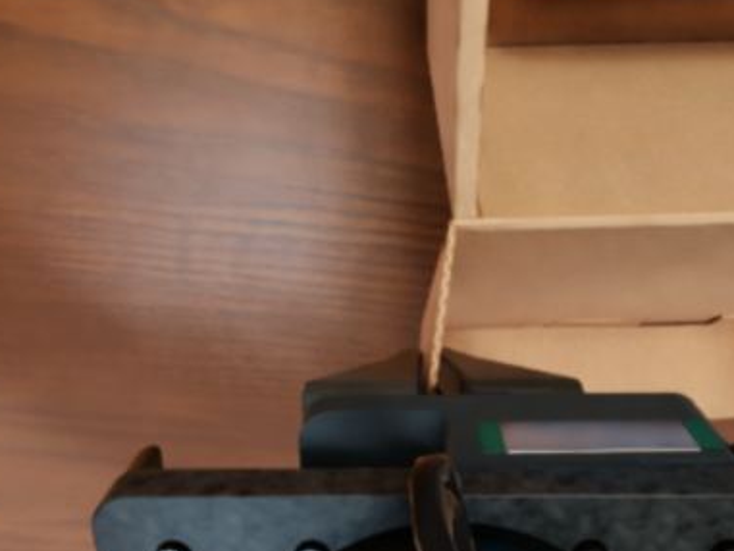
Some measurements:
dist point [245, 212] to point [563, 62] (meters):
0.122
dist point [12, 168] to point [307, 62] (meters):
0.112
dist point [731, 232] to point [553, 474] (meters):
0.074
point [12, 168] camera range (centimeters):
23.6
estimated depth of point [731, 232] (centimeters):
13.4
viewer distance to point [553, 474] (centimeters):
9.4
